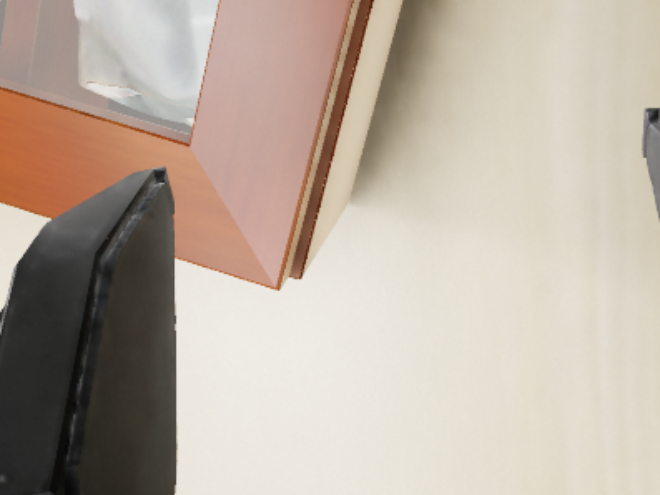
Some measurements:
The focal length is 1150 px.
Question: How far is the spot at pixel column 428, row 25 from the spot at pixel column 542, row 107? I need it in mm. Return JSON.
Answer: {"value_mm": 30}

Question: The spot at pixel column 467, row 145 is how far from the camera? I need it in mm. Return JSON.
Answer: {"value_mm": 251}

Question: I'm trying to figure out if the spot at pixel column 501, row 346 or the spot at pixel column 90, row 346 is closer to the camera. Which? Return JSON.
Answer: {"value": "spot at pixel column 90, row 346"}

